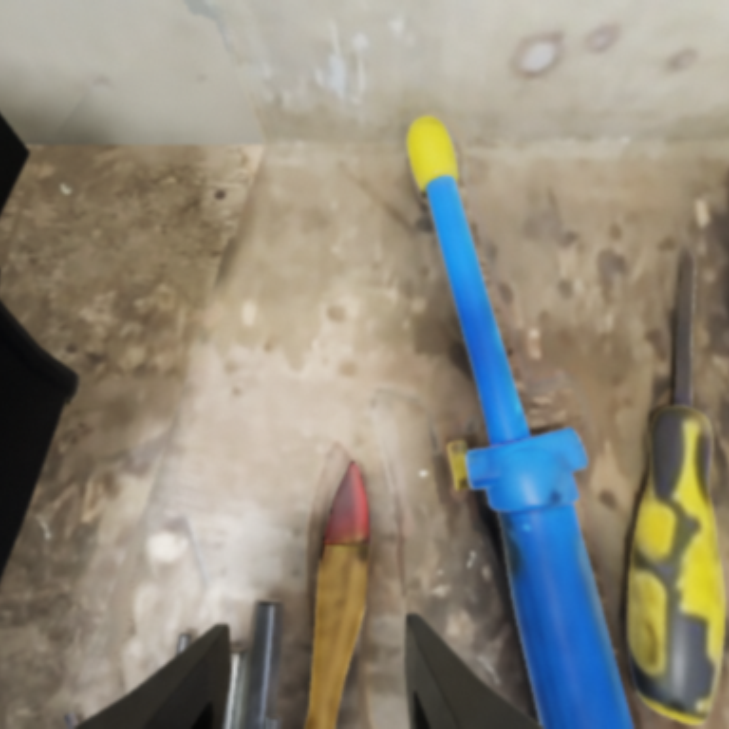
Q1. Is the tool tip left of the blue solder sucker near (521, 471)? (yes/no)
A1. yes

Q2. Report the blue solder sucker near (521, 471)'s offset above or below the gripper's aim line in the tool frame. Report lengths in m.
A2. up 0.017 metres

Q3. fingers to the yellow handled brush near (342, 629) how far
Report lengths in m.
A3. roughly 0.058 metres

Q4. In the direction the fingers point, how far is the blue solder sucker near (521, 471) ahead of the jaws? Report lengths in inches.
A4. roughly 2.2 inches

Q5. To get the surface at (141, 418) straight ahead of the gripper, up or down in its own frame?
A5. up

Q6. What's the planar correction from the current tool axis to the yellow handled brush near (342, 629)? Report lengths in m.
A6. right 0.005 metres, then down 0.034 metres

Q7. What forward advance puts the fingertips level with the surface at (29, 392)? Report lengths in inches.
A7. roughly 1.5 inches

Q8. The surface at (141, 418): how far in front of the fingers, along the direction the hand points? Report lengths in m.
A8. roughly 0.095 metres

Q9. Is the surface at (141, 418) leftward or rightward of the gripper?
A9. left

